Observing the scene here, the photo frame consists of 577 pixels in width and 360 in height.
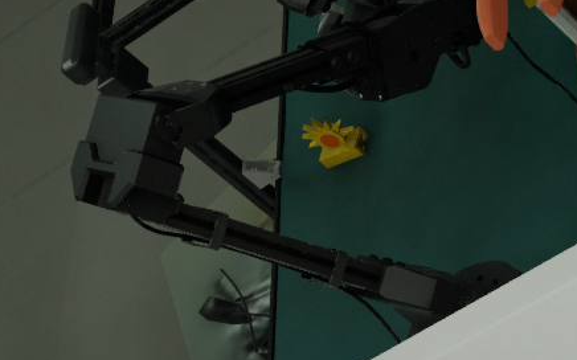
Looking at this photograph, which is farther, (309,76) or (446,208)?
(446,208)

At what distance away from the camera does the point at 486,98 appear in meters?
2.595

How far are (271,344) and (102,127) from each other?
60.2cm

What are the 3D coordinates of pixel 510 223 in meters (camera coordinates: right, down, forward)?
(0.199, 0.039, 2.450)

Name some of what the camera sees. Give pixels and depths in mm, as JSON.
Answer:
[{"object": "yellow spiky block", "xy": [340, 139], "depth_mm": 2689}]

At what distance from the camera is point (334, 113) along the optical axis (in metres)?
2.773

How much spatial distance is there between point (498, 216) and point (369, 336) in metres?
0.163

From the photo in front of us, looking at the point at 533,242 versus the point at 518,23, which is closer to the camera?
the point at 533,242

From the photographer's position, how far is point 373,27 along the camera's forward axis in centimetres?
213.3

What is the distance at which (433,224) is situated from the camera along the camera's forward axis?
2.534 meters

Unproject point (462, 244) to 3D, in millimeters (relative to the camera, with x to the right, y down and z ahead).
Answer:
(158, 58, 2483)

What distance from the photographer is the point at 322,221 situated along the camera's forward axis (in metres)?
2.669

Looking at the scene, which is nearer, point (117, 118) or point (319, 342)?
point (117, 118)

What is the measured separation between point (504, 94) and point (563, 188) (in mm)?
180

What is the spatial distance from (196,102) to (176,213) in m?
0.087

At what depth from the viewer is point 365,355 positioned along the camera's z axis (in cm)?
248.6

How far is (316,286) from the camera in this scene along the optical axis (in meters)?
2.609

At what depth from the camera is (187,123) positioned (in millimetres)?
2002
